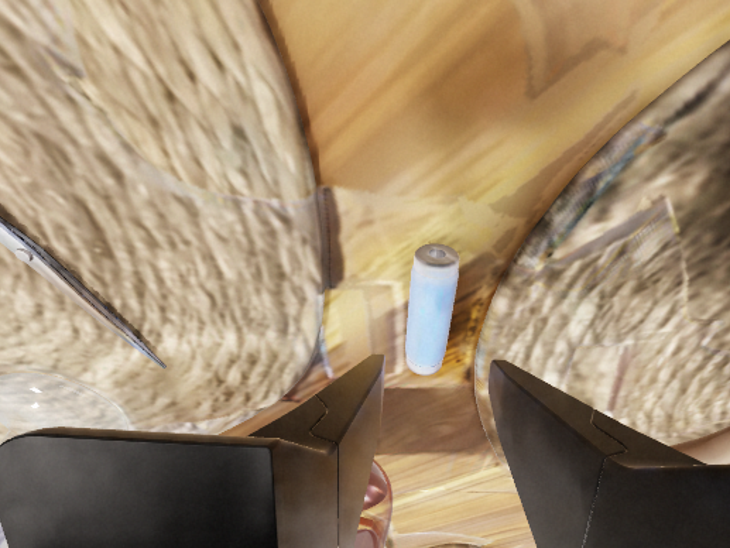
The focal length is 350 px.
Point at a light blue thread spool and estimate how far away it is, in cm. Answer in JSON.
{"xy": [431, 284], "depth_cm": 11.9}
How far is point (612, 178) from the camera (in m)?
0.107
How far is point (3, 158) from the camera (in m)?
0.112
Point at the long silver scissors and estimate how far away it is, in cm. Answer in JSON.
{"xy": [37, 256], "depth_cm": 12.9}
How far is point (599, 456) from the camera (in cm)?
5.5
